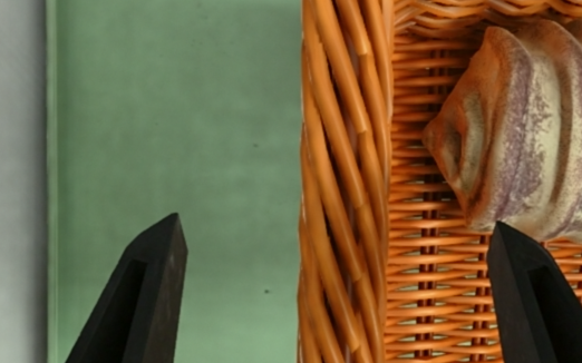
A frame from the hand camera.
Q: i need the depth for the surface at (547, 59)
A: around 182 mm
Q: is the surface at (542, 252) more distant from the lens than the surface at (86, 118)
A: no
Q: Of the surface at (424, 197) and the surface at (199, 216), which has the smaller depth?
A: the surface at (424, 197)
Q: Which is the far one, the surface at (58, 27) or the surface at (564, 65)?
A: the surface at (58, 27)
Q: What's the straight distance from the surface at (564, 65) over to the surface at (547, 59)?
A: around 6 mm
